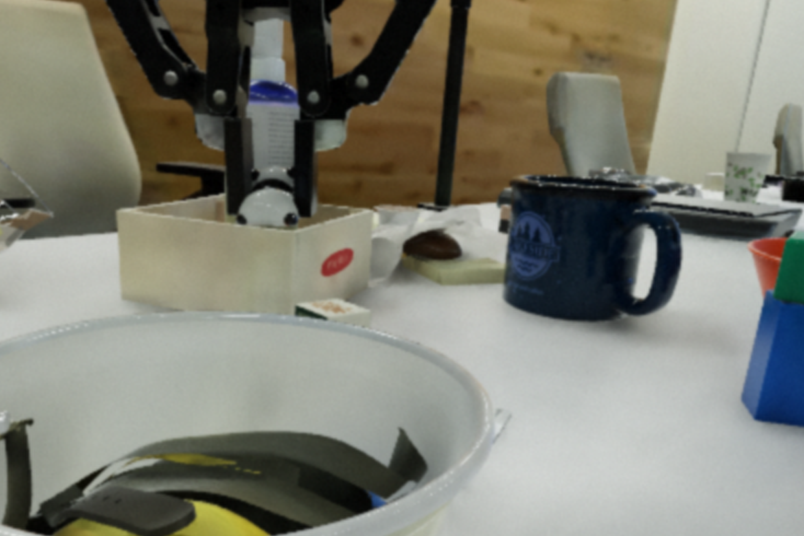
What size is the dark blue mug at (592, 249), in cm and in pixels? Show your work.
True span: about 11.9 cm
Edges: (507, 244), (682, 256)
Span in the image = sqrt((682 - 507)^2 + (256 - 244)^2) = 175 px
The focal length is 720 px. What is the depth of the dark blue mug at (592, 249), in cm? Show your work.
Depth = focal length * true span / span in the image = 720 * 11.9 / 175 = 49.0 cm
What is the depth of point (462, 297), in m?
0.56
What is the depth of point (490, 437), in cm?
13.4
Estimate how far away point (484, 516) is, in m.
0.26
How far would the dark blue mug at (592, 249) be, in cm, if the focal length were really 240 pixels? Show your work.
Depth = focal length * true span / span in the image = 240 * 11.9 / 175 = 16.3 cm
